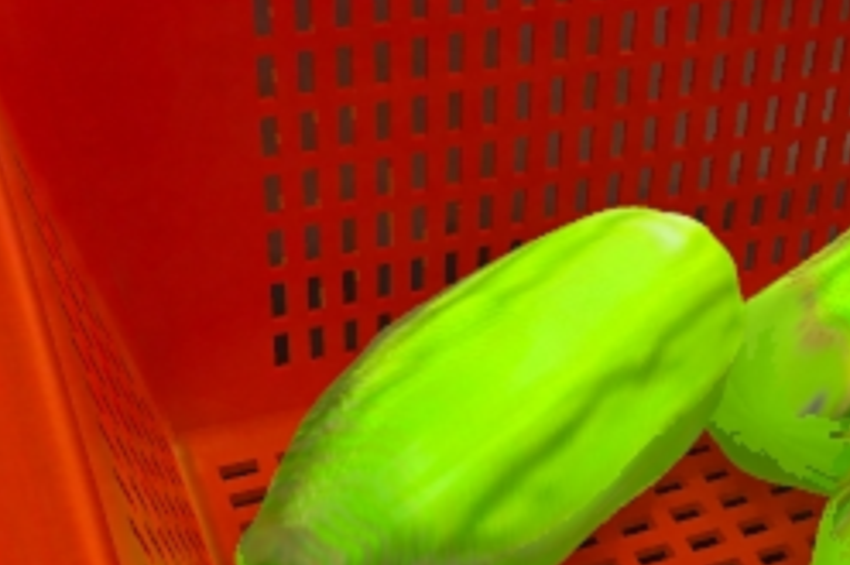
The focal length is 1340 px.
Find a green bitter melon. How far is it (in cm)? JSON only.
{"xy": [447, 511], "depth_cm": 21.1}
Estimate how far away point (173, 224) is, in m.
0.25
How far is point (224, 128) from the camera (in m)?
0.24
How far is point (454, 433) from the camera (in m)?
0.22
